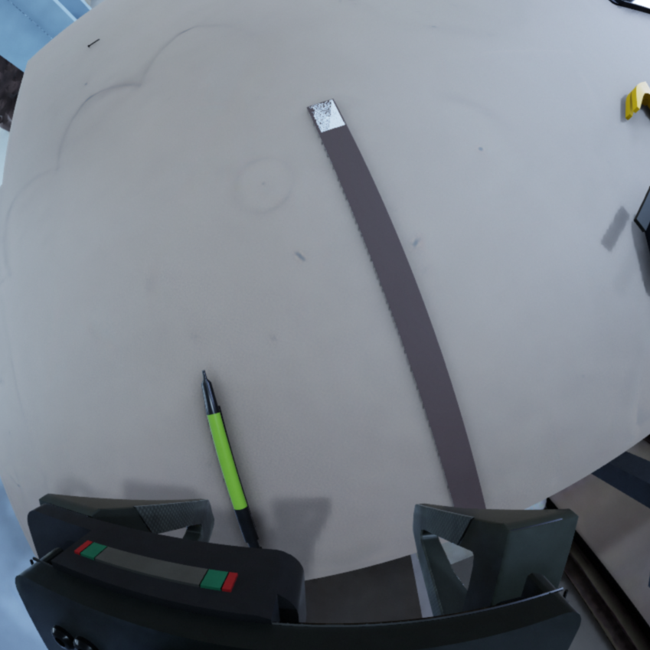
How far does point column 596, row 361 sit from the gripper fingertips in mm?
Answer: 222 mm.
To aim at point column 289, row 29, where should the TCP go, across and up or down in mm?
Answer: 32 mm left and 369 mm up.
Could you work out how far sideways the hand needs to shift to line up with point column 455, row 25 in mm?
Answer: 123 mm right.
In gripper-forward terms, how far away is point column 455, row 25 from the tips in mm?
Answer: 71 mm.
